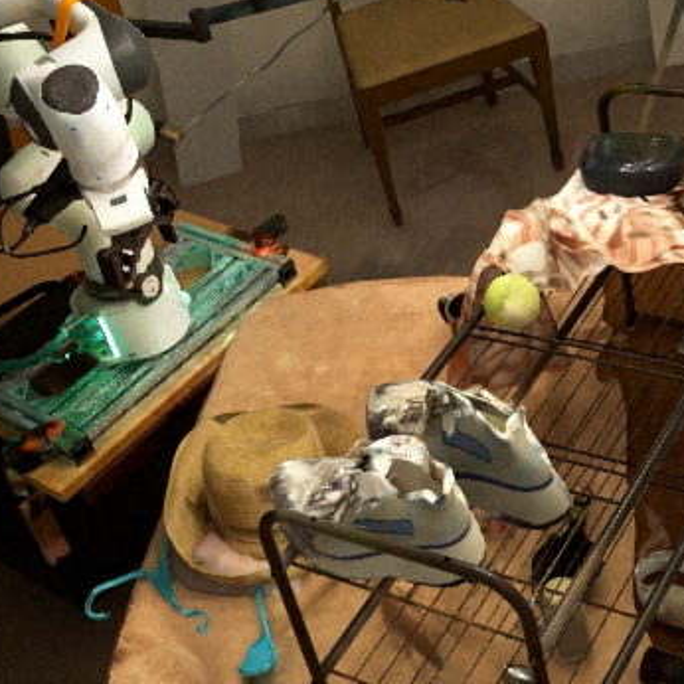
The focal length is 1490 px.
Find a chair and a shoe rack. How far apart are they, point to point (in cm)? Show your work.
Chair: at (416, 26), depth ≈ 376.9 cm
Shoe rack: at (568, 601), depth ≈ 137.1 cm
Gap in the image plane ≈ 94.8 cm
Depth gap = 376.9 - 137.1 = 239.8 cm
Total distance = √(gap in the image plane² + depth gap²) = √(94.8² + 239.8²) = 257.9 cm
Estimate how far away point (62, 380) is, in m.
2.381
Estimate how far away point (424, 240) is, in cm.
379.9
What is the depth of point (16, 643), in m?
3.029
